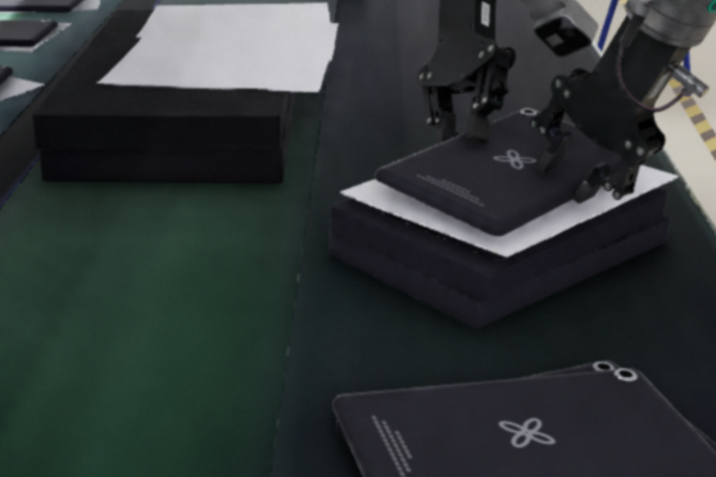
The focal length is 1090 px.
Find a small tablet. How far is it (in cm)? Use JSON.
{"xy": [547, 432], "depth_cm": 64.5}
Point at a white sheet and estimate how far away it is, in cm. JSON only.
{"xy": [236, 72], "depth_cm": 115.0}
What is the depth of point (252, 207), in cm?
101.4
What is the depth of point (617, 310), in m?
0.819
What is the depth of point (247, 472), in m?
0.655
